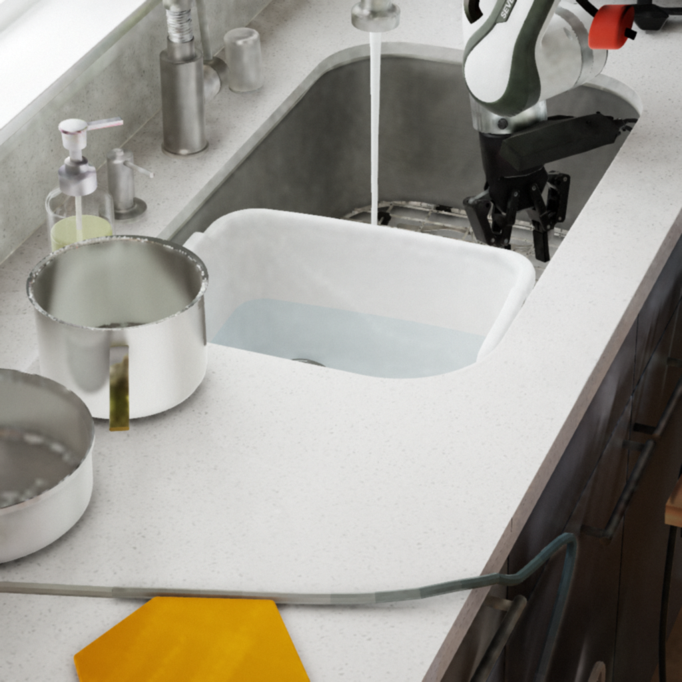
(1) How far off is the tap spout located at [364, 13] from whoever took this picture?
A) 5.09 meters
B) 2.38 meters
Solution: B) 2.38 meters
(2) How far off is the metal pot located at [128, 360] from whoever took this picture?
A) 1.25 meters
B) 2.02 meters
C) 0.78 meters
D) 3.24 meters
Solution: B) 2.02 meters
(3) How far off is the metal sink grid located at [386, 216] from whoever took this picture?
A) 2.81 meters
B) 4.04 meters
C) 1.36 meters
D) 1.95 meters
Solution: A) 2.81 meters
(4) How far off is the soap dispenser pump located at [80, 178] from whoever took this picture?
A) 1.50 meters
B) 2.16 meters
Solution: B) 2.16 meters
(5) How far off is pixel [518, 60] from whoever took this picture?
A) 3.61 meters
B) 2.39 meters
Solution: B) 2.39 meters
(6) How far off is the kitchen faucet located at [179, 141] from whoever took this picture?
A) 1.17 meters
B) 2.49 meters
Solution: B) 2.49 meters
